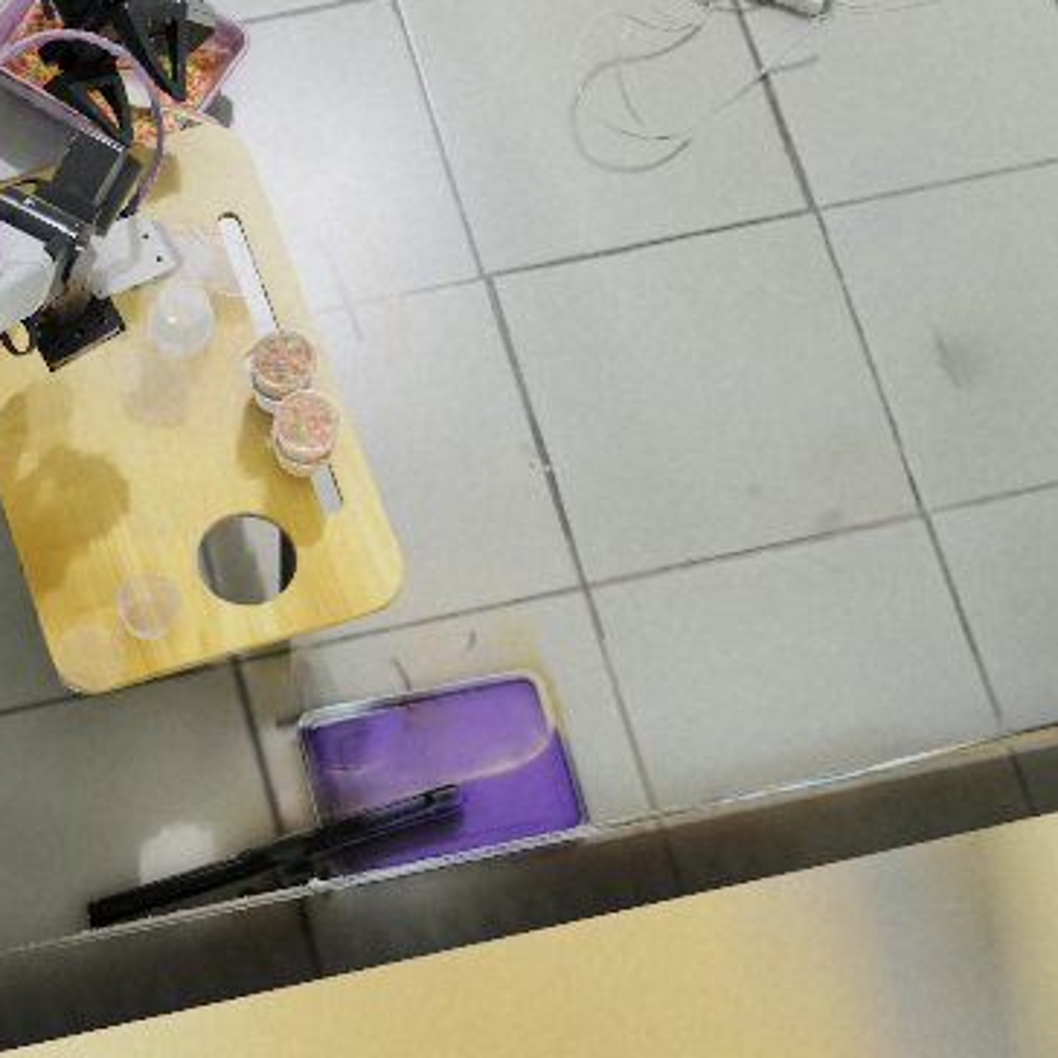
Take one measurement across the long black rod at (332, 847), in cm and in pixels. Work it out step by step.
Physical size ≈ 32.4 cm
Edges: (90, 926), (464, 805)
Size in the image = √((464 − 90)² + (926 − 805)²) = 393 px
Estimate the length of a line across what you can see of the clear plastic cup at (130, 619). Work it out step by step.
Physical size ≈ 12.0 cm
Edges: (61, 685), (171, 581)
Size in the image = √((171 − 61)² + (685 − 581)²) = 151 px
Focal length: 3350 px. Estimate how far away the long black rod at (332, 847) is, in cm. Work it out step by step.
Depth = focal length × physical size / size in the image = 3350 × 32.4 / 393 = 276.2 cm
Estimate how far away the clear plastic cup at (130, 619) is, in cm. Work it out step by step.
Depth = focal length × physical size / size in the image = 3350 × 12.0 / 151 = 266.2 cm
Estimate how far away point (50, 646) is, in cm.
260.9
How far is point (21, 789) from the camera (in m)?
2.791
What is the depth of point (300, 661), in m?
2.841
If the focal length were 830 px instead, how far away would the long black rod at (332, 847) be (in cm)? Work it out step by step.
Depth = focal length × physical size / size in the image = 830 × 32.4 / 393 = 68.4 cm
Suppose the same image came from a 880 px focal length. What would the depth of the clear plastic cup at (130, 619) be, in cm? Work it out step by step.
Depth = focal length × physical size / size in the image = 880 × 12.0 / 151 = 69.9 cm
